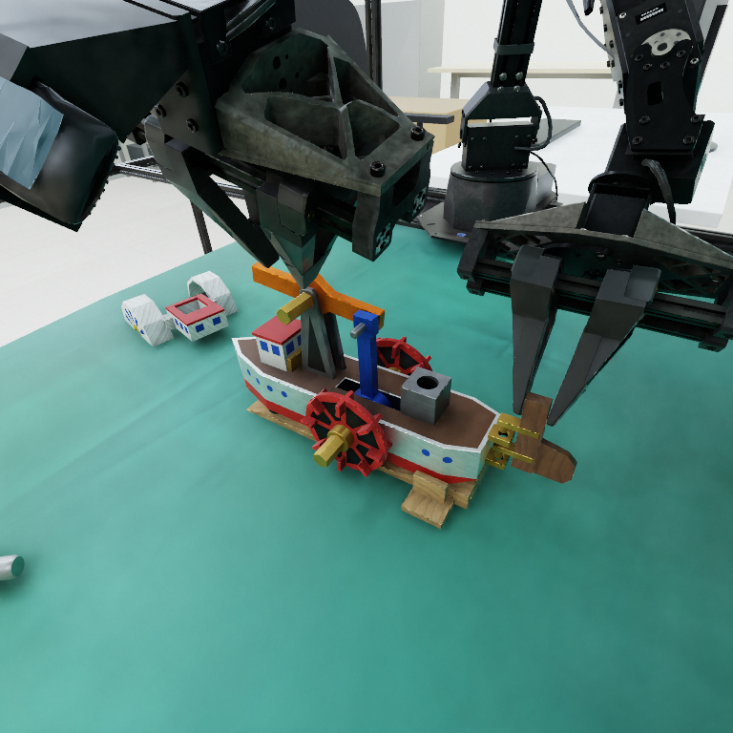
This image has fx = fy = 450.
Give me the range from the camera to the pin at 303,303. Report lengths in centimeters. Number only.
30.5
Find the distance between the point at 112,567 and the paddle wheel assembly at 345,439. Report lengths in centimeters. Number only.
16.9
How much farther from the camera is the white boat structure at 188,315 than the point at 260,87 in centimeters? Number only.
31.7
